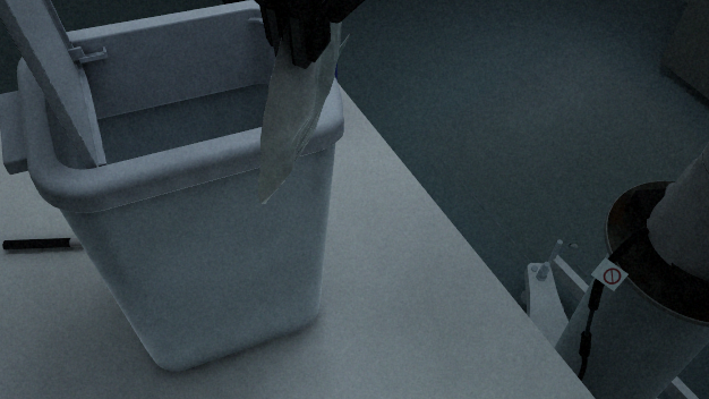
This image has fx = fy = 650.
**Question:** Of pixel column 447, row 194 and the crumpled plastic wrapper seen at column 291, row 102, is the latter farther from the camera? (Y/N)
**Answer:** N

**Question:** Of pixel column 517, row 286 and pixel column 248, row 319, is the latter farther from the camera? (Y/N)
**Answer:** N

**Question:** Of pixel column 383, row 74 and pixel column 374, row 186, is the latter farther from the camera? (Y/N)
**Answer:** N

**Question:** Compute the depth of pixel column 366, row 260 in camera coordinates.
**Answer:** In camera coordinates, pixel column 366, row 260 has a depth of 829 millimeters.

